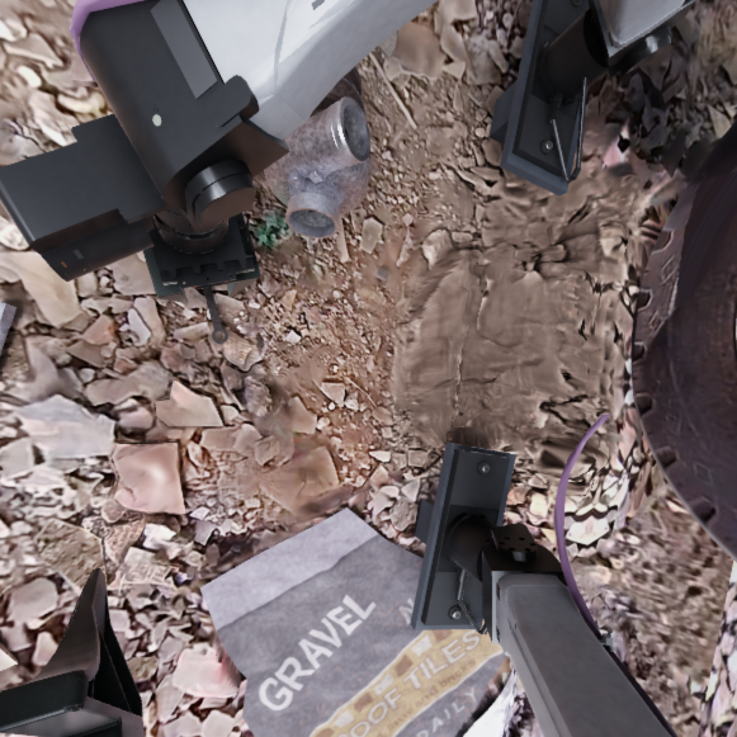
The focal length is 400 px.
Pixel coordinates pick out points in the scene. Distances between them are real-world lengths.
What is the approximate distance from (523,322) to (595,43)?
0.942 feet

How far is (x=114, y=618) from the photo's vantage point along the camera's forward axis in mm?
404

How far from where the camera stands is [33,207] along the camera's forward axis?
0.211 m

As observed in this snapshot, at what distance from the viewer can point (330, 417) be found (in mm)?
520

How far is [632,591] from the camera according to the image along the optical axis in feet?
2.357

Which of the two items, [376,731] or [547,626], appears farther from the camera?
[376,731]

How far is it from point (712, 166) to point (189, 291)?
0.714 meters

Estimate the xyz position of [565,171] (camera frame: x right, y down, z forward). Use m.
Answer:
(0.233, -0.229, 0.521)

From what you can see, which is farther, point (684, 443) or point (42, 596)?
point (684, 443)

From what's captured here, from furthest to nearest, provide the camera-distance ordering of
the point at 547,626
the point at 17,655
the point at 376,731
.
the point at 376,731 → the point at 17,655 → the point at 547,626

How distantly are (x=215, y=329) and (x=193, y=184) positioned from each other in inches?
10.97

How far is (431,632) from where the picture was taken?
54.5 centimetres

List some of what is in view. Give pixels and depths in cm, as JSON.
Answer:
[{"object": "short grey metal pipe", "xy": [4, 315], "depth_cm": 38.2}, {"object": "large reddish slab", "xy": [161, 464], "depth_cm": 42.3}, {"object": "grey printed sack", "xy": [301, 637], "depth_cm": 46.9}]

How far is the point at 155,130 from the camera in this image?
18.7 centimetres

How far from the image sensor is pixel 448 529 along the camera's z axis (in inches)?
17.74

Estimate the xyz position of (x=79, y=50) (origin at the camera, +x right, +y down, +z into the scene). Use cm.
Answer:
(-13.0, -14.0, 19.2)

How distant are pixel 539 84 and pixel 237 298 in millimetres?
428

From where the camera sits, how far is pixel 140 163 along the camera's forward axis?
0.231m
